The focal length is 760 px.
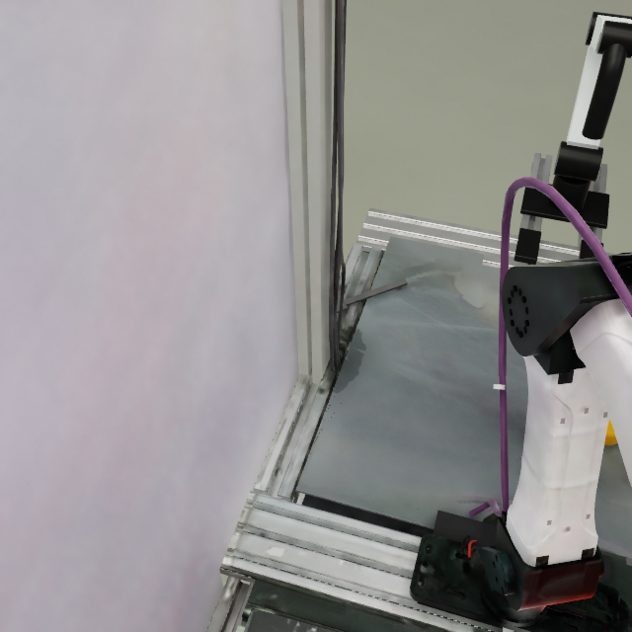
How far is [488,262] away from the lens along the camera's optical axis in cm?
111.4

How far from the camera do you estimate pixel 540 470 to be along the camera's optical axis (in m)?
0.588

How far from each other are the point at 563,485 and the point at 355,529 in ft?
1.022

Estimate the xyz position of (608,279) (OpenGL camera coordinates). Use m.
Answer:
(0.169, 0.021, -0.440)

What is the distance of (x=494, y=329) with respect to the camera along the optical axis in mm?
1020

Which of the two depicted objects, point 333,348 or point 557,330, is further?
point 333,348

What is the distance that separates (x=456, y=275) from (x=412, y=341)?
0.474 feet

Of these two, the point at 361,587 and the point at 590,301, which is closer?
the point at 590,301

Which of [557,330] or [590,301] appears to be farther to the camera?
[557,330]

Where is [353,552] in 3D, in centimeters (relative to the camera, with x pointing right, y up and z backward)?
(3.9, -25.2, -81.2)

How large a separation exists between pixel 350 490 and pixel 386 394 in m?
0.142

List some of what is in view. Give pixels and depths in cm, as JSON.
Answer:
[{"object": "flat grey bar", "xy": [367, 293], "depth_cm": 106.0}]

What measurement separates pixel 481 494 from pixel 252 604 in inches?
10.95

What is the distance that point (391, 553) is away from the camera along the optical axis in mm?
811

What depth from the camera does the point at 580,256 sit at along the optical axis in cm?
110.3

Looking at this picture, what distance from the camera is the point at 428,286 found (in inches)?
42.30

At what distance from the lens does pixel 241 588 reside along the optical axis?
0.829 metres

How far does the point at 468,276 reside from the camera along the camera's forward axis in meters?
1.088
